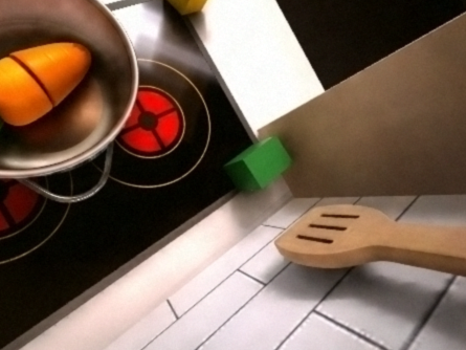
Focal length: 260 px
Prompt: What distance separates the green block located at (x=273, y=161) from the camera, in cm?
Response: Its depth is about 20.2 cm.

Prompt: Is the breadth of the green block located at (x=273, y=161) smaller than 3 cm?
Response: Nope

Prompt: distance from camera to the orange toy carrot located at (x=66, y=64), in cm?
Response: Its depth is about 16.5 cm.

